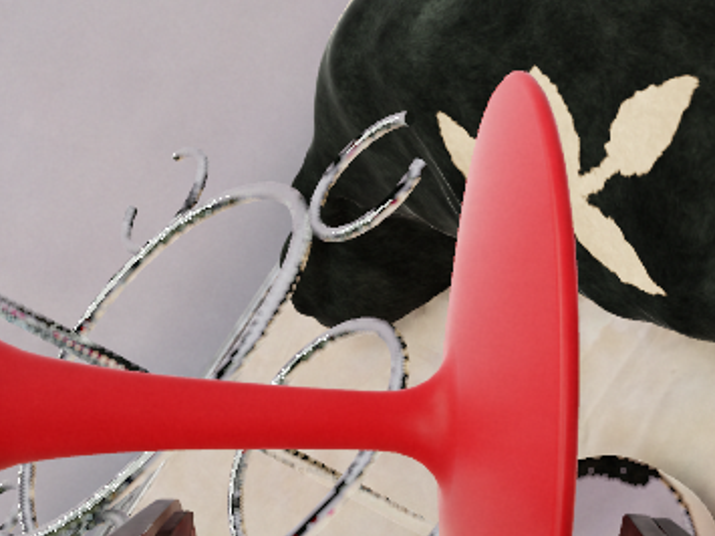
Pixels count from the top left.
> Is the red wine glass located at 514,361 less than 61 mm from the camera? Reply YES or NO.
NO.
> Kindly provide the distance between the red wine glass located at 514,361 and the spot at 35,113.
816 mm.
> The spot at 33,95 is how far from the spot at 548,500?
828 mm.
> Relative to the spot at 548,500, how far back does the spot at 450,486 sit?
32 mm.
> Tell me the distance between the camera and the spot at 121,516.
331 mm.
